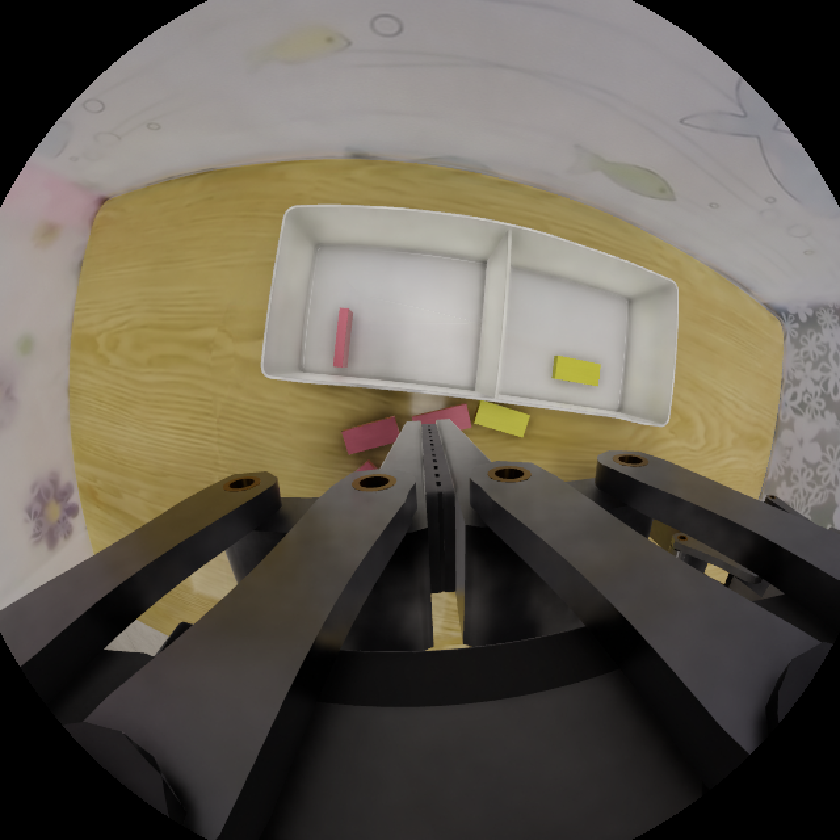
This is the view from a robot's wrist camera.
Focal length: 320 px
- How far are the tips of the gripper jaws from the pink block at [387, 432]?
- about 15.9 cm
- I need to point straight at the spot at pixel [479, 260]. How much left/right, how much up/down?
- right 4.8 cm; up 11.4 cm
- Q: in the tool frame, how should the end effector translate to align with the spot at pixel [373, 211]?
- left 3.2 cm; up 12.8 cm
- Shift the hand to face the yellow block at [574, 372]: how much over and up or down?
- right 13.0 cm; up 2.2 cm
- Where is the spot at pixel [684, 446] left-right relative to the gripper fingers, and how far?
- right 29.8 cm
- Looking at this photo, what's the depth of the spot at pixel [373, 211]?
- about 17.7 cm
- How much further along its pointing direction must the tool tip go to reach the level of the yellow block at [574, 372]?
- about 15.7 cm
